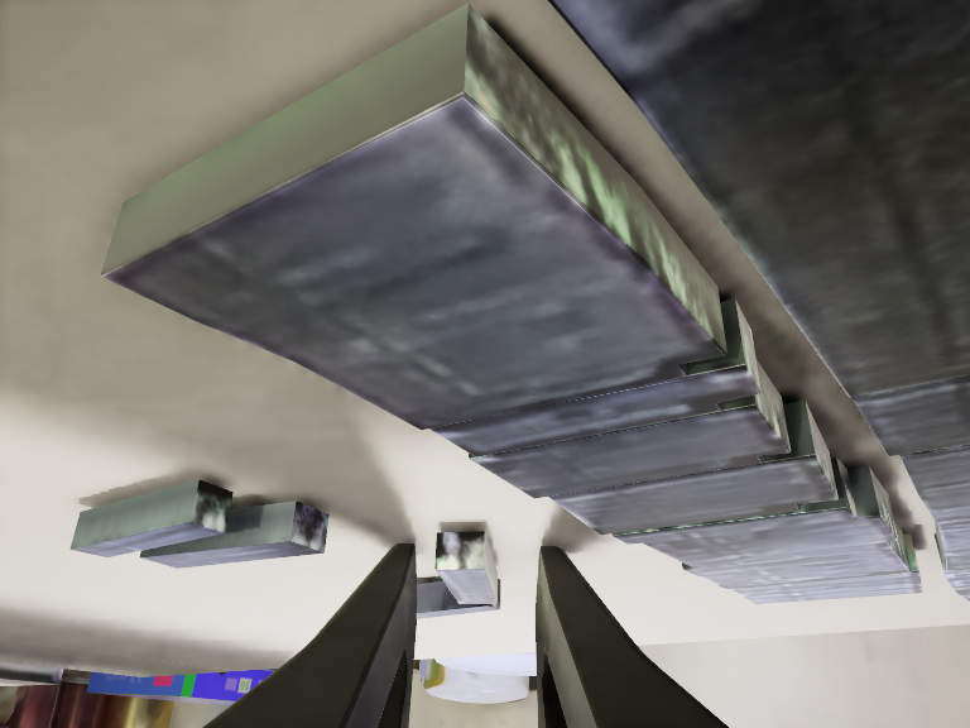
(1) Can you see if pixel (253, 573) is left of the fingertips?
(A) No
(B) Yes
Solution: B
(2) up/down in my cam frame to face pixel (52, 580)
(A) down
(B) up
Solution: A
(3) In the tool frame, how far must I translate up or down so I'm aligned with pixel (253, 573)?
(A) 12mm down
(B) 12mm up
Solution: A
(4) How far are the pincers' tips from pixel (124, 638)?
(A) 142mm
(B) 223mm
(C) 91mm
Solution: A
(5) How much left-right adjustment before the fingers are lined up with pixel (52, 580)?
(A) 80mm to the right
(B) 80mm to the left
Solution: B
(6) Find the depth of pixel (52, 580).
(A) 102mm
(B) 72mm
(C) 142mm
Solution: C
